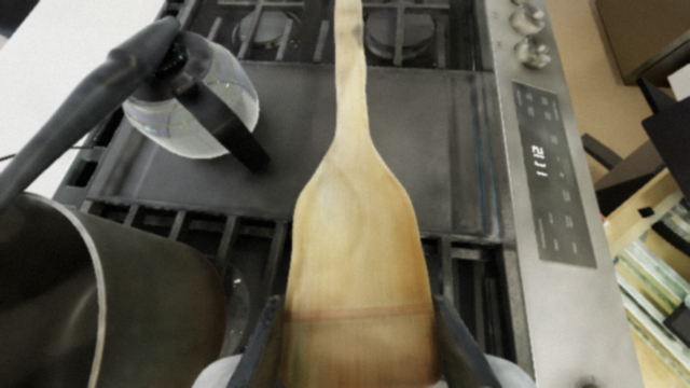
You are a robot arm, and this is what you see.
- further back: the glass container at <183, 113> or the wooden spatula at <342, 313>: glass container
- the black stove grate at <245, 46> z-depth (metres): 0.339
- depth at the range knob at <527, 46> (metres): 0.325
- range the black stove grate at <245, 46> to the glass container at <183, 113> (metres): 0.199
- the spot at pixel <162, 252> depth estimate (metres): 0.162
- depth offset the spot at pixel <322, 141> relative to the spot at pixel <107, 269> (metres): 0.171
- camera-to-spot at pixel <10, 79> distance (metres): 0.394
